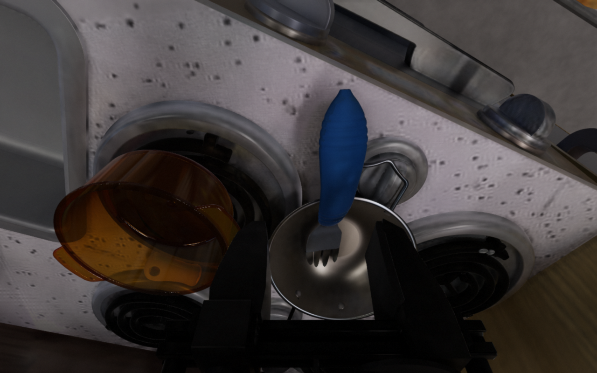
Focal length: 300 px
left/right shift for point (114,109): left: 11.3 centimetres
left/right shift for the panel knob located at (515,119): right: 15.9 centimetres
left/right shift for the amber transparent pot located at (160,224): left: 9.9 centimetres
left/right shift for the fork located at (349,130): right: 1.5 centimetres
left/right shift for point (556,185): right: 16.1 centimetres
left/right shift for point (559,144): right: 28.4 centimetres
